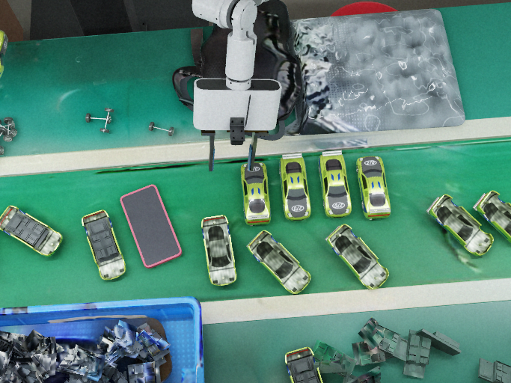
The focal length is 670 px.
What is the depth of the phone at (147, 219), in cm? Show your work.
Real span ≈ 16.9 cm
Opposite edges: (136, 190), (164, 262)
Span in pixels = √((164 - 136)² + (262 - 190)²) = 77 px
Distance = focal length · real span / span in pixels = 670 · 16.9 / 77 = 147.1 cm
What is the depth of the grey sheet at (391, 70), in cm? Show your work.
Real span ≈ 33.6 cm
Opposite edges: (300, 76), (454, 67)
Span in pixels = √((454 - 300)² + (76 - 67)²) = 154 px
Distance = focal length · real span / span in pixels = 670 · 33.6 / 154 = 146.2 cm
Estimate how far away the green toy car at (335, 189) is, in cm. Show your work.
Real span ≈ 14.1 cm
Opposite edges: (330, 151), (339, 217)
Span in pixels = √((339 - 330)² + (217 - 151)²) = 67 px
Distance = focal length · real span / span in pixels = 670 · 14.1 / 67 = 141.0 cm
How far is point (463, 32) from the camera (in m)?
1.536
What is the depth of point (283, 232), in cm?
137.5
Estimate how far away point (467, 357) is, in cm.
126.2
